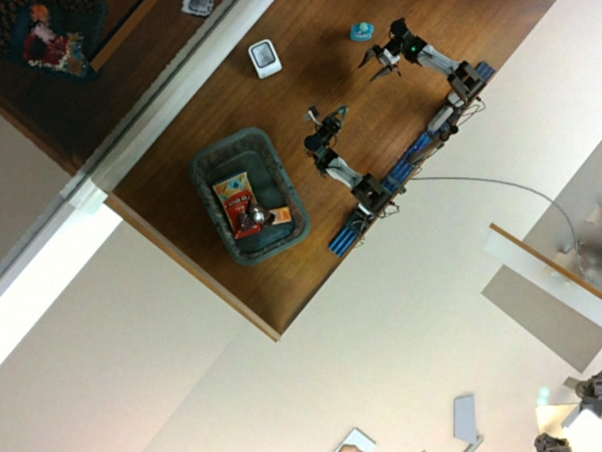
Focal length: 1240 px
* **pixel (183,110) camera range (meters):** 4.6
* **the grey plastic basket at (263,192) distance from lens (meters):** 4.5
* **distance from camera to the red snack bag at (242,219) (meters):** 4.5
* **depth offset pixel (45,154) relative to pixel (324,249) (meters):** -1.1
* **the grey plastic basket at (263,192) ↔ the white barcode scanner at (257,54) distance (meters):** 0.5
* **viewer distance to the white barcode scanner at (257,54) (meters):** 4.5
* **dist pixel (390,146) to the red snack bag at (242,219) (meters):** 0.6
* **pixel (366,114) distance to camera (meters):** 4.6
